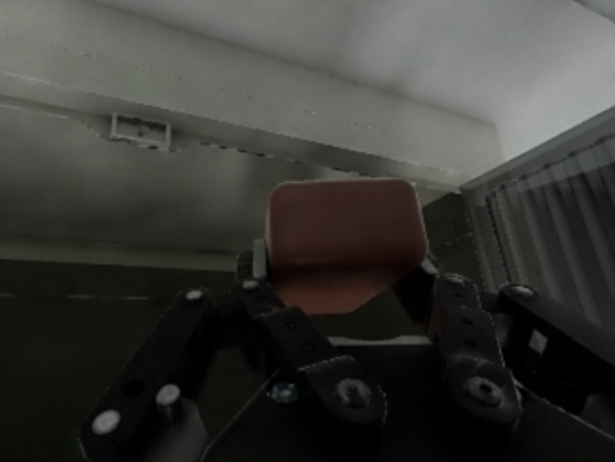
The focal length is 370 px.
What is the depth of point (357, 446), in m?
0.068
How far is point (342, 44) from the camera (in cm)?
17.8
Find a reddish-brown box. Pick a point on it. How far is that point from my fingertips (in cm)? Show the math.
Where the fingertips would meet: pixel (327, 255), depth ≈ 17.1 cm
Reddish-brown box: pixel (321, 232), depth ≈ 12.2 cm
Ahead = object depth − fingertip depth = 12.2 − 17.1 = -4.9 cm
Right of the fingertips ≈ -1.1 cm
Down from the fingertips ≈ -0.9 cm
Total distance = √(ahead² + right² + down²) = √((-4.9)² + (-1.1)² + (-0.9)²) = 5.1 cm
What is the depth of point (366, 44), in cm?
17.9
